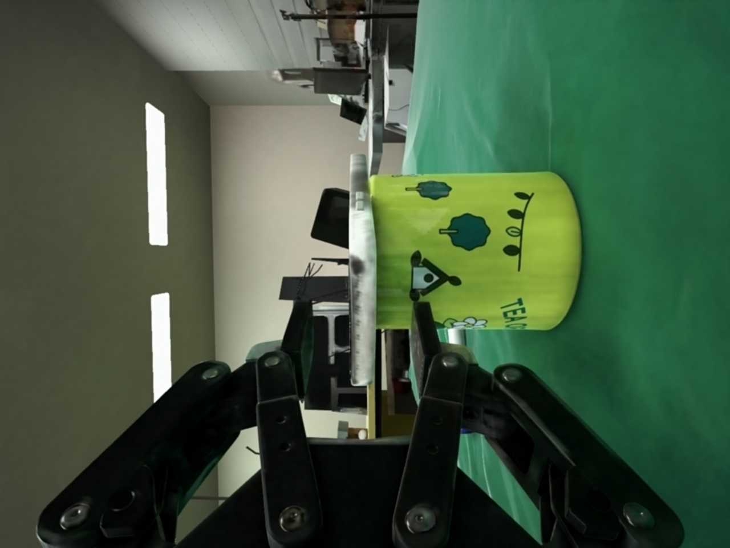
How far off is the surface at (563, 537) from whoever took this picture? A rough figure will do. 10cm
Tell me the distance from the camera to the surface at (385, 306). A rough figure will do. 20cm
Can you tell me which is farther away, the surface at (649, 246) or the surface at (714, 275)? the surface at (649, 246)
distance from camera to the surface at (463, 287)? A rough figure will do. 20cm
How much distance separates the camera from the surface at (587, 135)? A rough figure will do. 19cm
